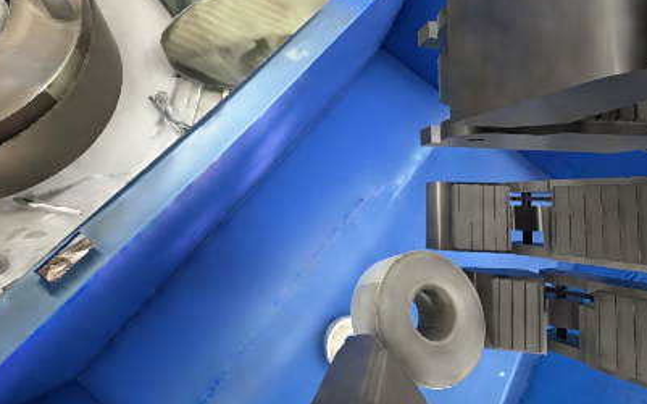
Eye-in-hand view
Prompt: distance camera the grey ring located at (459, 312)
Response: approx. 10.2 cm

Prompt: For this photo, is pixel (62, 206) or pixel (634, 259) closer to the camera?
Response: pixel (634, 259)

Prompt: I'm wondering how far pixel (494, 351) is from the grey ring located at (459, 312).
Response: approx. 21.6 cm

Prompt: Pixel (60, 272) is how far from the camera?
Response: approx. 23.6 cm

Prompt: Pixel (436, 370) — depth?
Response: approx. 9.4 cm

